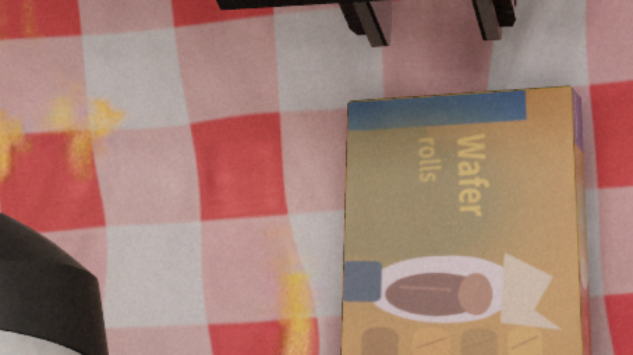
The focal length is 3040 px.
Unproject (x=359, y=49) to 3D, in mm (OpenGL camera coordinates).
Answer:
(17, 52, -1228)

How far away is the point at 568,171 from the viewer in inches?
46.28

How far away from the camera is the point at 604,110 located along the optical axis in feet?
3.942

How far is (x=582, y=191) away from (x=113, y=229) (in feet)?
0.637

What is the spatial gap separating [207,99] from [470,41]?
0.111 meters

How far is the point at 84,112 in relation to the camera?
1.251m

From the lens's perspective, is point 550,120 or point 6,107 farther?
point 6,107

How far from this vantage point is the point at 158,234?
1.236m

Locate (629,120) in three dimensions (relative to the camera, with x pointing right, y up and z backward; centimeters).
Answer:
(12.3, 2.3, -119.9)

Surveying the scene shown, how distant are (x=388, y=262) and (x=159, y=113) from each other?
0.404ft

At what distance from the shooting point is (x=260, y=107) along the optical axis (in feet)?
4.048

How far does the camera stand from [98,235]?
124.2 cm

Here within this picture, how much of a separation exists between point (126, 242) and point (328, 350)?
0.314 ft

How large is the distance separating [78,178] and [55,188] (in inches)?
0.42

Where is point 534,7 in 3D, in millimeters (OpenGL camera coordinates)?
(87, 68, -1214)

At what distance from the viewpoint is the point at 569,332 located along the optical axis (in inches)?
45.94

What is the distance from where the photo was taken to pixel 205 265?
123.0 centimetres

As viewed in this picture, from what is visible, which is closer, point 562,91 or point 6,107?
point 562,91

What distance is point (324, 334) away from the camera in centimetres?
121.5

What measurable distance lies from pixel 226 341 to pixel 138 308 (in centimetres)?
3.9
